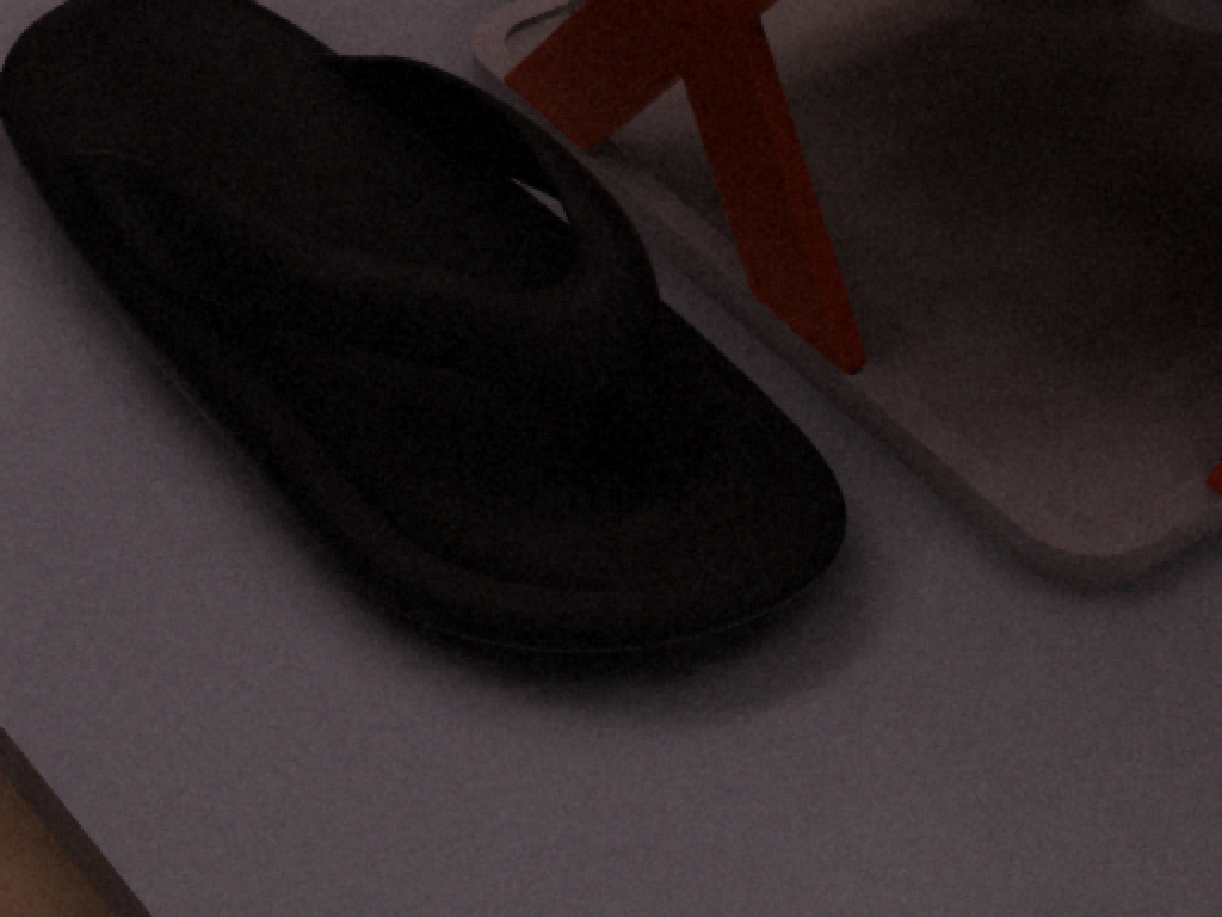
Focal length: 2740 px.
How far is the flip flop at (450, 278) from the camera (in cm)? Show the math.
True size: about 10.7 cm
Edges: (244, 460), (582, 163)
Size in the image = sqrt((582 - 244)^2 + (460 - 163)^2) = 450 px
Depth = focal length * true size / size in the image = 2740 * 10.7 / 450 = 65.2 cm
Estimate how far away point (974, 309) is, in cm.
71.2
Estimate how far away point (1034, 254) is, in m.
0.730
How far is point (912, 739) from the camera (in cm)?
61.9
